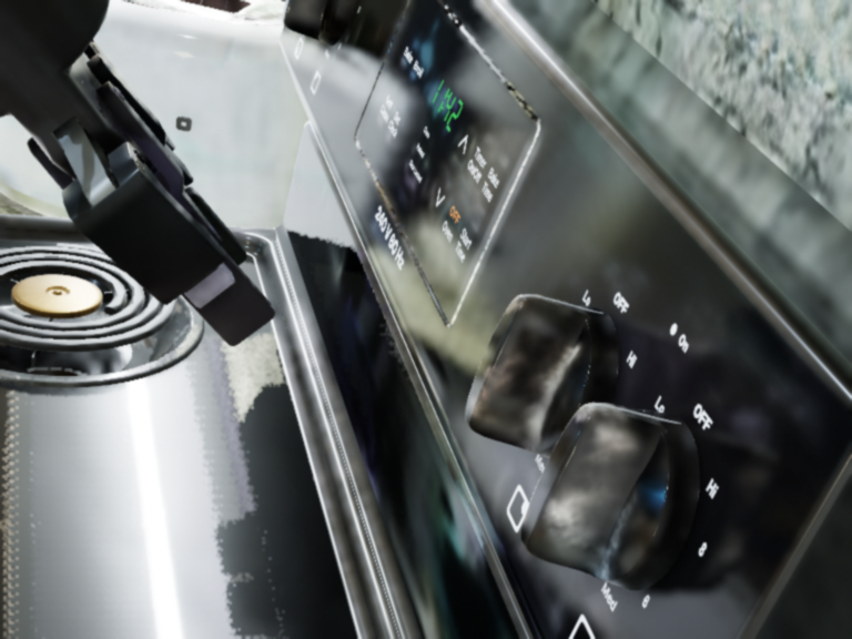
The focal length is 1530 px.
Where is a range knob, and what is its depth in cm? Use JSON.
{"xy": [626, 487], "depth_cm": 44.2}
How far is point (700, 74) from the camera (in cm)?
64.1
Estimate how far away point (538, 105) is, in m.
0.614
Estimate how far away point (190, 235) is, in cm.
50.2
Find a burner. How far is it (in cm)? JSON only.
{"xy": [38, 302], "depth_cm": 96.1}
